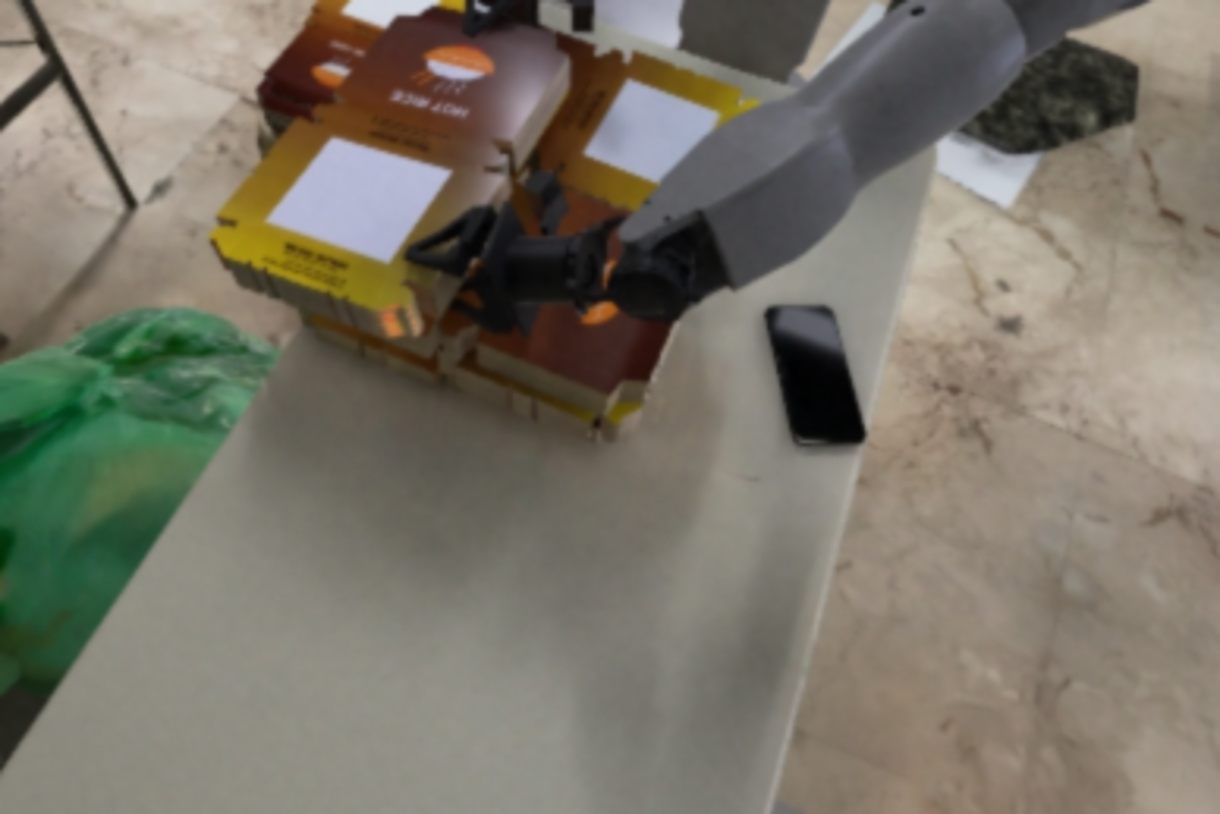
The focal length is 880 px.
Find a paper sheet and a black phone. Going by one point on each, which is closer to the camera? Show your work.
Paper sheet: pixel (1004, 190), depth ≈ 211.6 cm
Black phone: pixel (812, 413), depth ≈ 92.8 cm
Depths: 92.8 < 211.6
Closer: black phone
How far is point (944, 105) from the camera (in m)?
0.655
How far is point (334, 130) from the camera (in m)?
0.876
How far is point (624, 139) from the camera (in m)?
1.004
